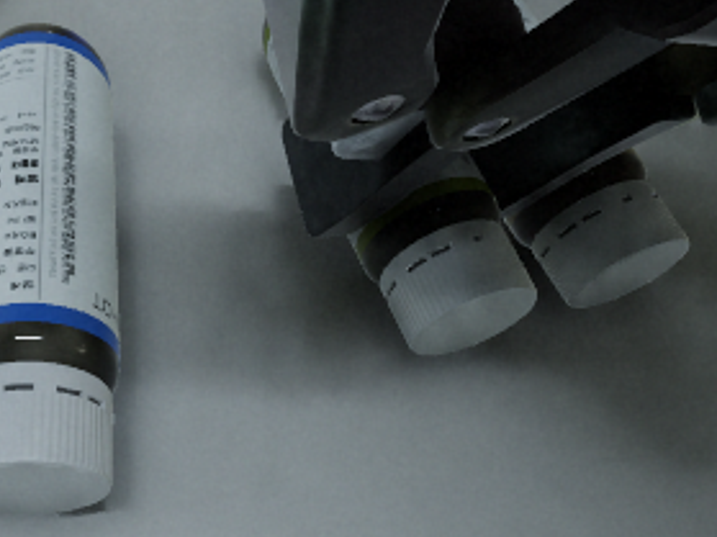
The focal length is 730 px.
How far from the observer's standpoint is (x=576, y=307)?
0.515 ft

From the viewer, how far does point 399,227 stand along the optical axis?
0.129m

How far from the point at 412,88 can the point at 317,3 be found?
0.071 feet

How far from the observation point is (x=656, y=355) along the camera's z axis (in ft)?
0.534

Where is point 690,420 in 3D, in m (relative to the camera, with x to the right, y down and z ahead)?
(0.058, 0.030, 0.156)

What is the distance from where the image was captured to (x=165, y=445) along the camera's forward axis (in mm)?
107

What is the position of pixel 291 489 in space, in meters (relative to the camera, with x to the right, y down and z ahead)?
(-0.011, 0.035, 0.112)

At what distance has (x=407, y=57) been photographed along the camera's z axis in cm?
6.9

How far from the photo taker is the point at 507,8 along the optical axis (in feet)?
0.300

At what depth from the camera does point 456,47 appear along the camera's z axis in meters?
0.085

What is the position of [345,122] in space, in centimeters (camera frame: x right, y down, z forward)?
(-0.3, -1.4, 7.9)

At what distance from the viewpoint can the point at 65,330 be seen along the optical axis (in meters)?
0.086

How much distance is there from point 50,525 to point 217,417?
0.032 m

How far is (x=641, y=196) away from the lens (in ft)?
0.491
